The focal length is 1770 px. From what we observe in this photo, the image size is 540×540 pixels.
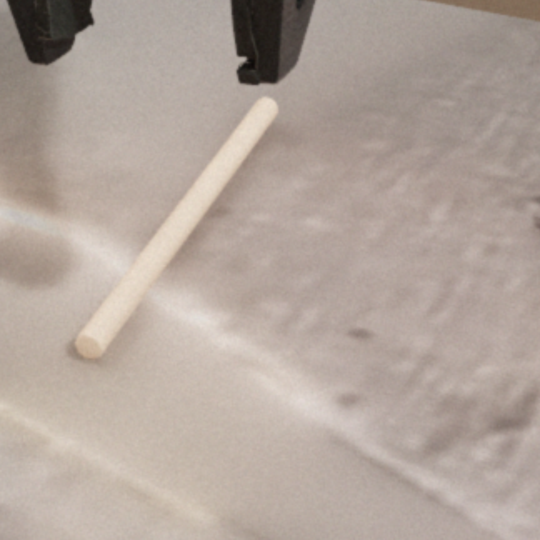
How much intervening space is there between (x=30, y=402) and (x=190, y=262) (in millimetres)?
48

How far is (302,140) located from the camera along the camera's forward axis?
35.0 cm

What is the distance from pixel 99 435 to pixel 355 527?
43mm

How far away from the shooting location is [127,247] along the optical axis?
31.6 centimetres

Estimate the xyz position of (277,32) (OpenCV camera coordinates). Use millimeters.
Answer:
(1, -32, 238)

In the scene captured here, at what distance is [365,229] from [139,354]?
55mm

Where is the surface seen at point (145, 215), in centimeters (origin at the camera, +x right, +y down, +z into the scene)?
(-2.3, -1.0, 32.5)

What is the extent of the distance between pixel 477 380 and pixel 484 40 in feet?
0.42

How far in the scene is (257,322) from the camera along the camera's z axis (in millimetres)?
296

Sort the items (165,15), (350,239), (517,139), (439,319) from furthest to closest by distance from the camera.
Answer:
(165,15) > (517,139) > (350,239) > (439,319)

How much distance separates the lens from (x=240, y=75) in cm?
24.3

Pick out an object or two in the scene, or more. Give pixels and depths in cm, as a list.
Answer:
- thin wooden stick (129, 294): 29.4 cm

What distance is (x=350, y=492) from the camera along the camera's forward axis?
259 mm

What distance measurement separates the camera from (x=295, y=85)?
371 mm

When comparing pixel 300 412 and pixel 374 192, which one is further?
pixel 374 192

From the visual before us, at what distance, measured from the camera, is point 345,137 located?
1.153 feet

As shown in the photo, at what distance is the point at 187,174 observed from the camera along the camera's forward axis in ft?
1.11

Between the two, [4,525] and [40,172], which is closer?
[4,525]
